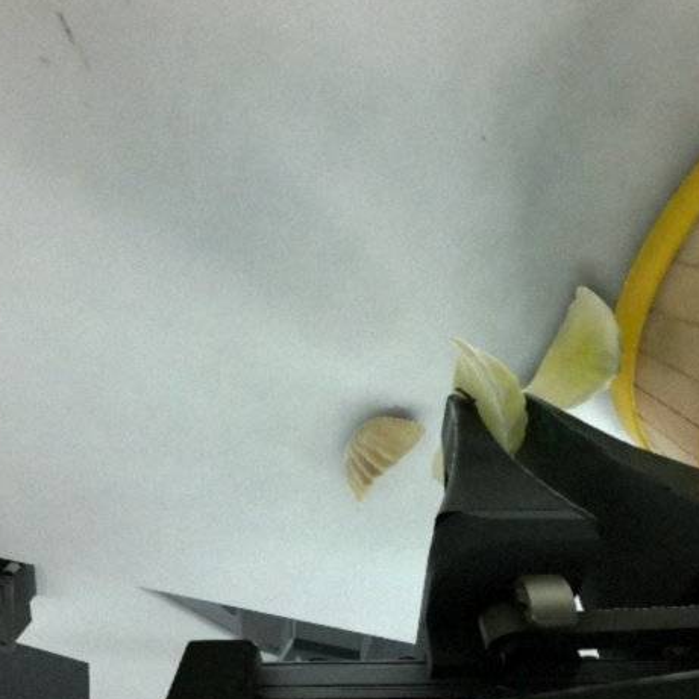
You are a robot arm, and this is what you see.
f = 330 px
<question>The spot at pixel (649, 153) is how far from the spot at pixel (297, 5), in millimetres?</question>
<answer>131 millimetres</answer>
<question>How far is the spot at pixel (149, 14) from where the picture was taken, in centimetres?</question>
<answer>11.9 centimetres</answer>
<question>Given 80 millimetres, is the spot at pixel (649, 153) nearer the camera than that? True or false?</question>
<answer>False</answer>
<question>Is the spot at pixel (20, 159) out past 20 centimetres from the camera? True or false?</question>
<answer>False</answer>
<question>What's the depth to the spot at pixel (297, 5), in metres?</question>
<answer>0.115 metres</answer>
